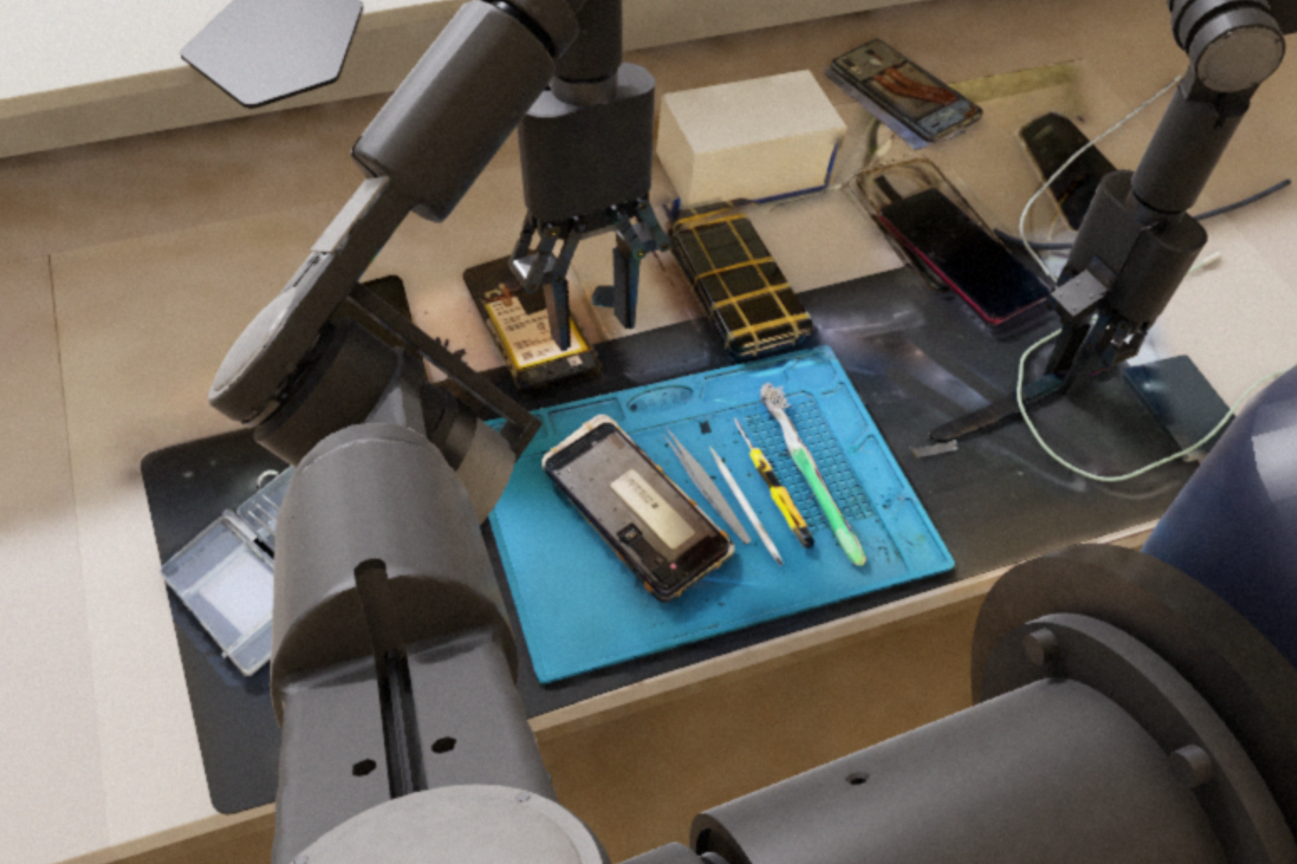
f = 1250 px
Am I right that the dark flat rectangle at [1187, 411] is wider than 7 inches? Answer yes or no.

No.

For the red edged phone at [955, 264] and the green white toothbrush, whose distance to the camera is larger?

The red edged phone.

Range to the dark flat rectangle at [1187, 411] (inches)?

Approx. 42.4 inches.

